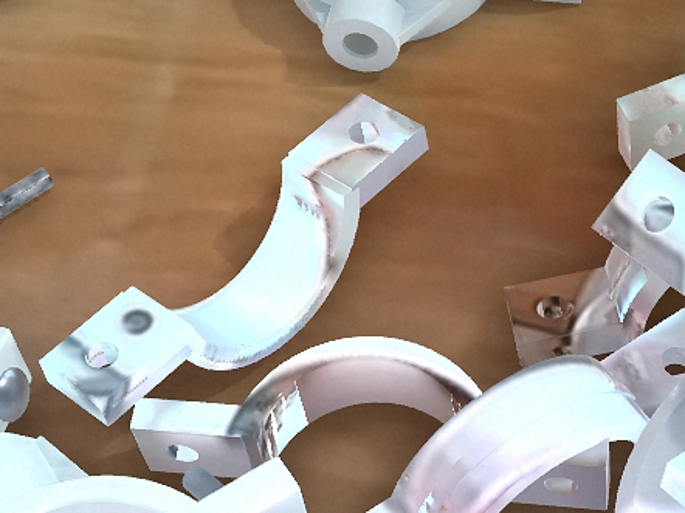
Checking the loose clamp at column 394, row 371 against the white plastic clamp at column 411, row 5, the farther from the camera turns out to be the white plastic clamp.
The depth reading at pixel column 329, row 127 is 380 millimetres.
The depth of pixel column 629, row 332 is 359 millimetres.
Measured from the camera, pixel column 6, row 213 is 401 millimetres away.
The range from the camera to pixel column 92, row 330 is 354 millimetres.
